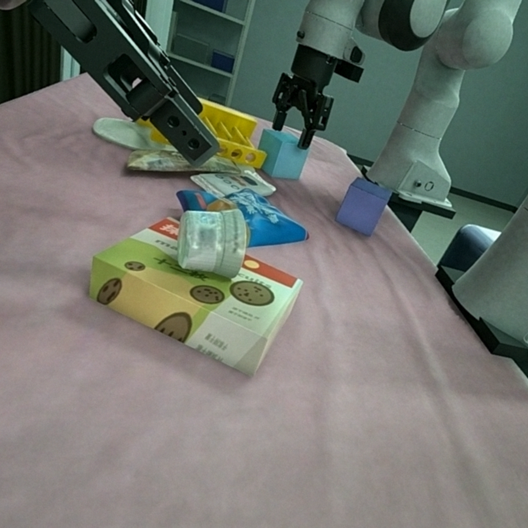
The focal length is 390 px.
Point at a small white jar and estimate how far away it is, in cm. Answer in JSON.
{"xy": [196, 240], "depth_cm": 29.7}
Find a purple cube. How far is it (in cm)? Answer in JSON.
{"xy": [360, 212], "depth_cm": 63.6}
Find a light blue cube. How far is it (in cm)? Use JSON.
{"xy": [282, 157], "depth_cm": 72.8}
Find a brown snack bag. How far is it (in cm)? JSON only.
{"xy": [159, 161], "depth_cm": 55.8}
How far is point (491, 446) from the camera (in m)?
0.330
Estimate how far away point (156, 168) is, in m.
0.553
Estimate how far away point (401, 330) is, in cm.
43.8
